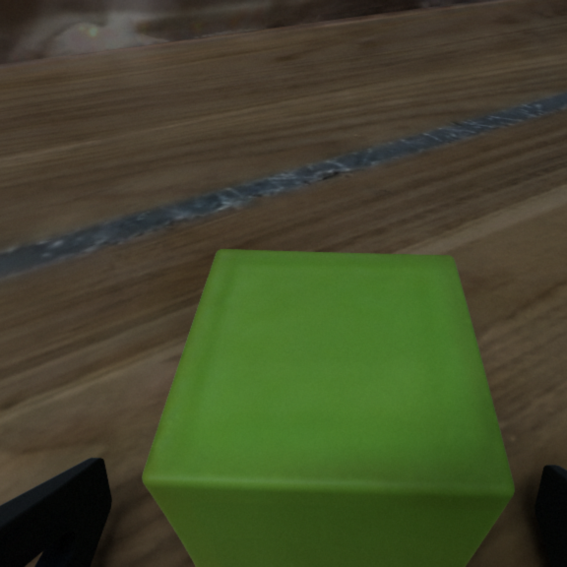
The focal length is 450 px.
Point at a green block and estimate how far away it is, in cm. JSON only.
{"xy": [324, 463], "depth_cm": 6.7}
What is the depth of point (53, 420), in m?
0.131
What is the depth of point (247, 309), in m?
0.091
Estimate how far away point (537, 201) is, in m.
0.220
